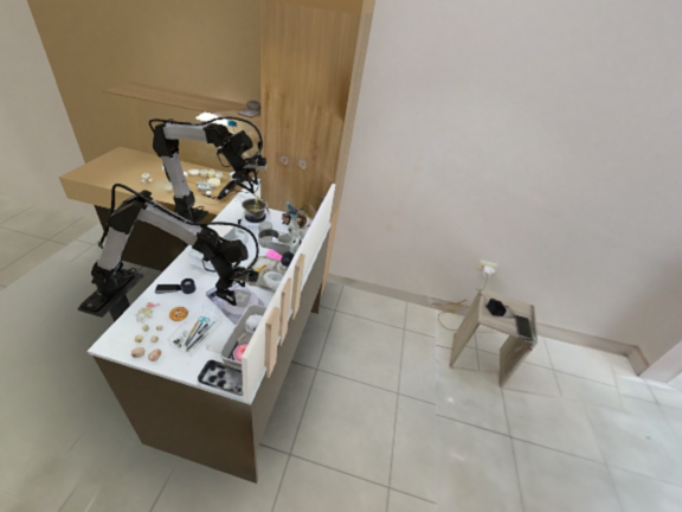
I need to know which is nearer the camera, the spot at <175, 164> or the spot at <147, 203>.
the spot at <147, 203>

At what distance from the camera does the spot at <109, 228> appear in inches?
39.9 inches

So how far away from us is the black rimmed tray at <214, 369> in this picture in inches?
41.6 inches

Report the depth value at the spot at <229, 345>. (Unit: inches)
43.0 inches

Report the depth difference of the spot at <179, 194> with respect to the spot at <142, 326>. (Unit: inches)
13.9 inches

